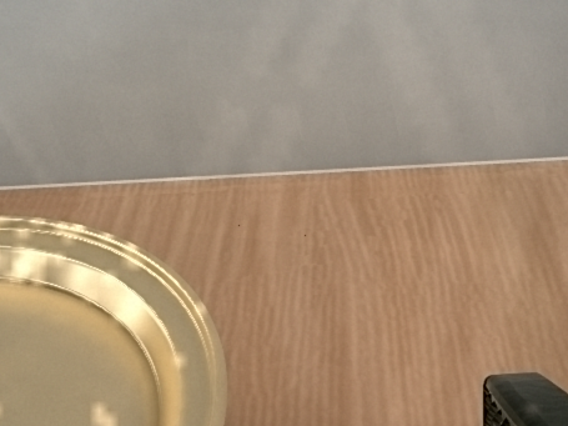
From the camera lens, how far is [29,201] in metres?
0.451

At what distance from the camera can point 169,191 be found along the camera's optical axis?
447 mm

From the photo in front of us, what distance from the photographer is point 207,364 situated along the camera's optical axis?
252mm

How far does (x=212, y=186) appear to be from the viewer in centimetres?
44.7

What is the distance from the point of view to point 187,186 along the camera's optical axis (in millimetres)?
449

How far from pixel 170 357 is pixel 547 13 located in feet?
0.739

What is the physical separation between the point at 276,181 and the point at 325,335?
101 mm

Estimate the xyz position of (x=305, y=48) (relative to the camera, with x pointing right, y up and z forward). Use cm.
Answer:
(0.8, 6.5, 41.9)

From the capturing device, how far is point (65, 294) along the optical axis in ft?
0.958

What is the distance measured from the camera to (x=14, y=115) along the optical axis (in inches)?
17.46

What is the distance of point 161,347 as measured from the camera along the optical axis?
26.4 centimetres

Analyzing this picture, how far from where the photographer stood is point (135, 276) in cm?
28.4

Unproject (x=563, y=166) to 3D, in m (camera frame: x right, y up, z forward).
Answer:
(0.115, 0.019, 0.435)

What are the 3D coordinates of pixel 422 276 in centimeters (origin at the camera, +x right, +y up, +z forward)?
(5.0, -2.3, 38.5)
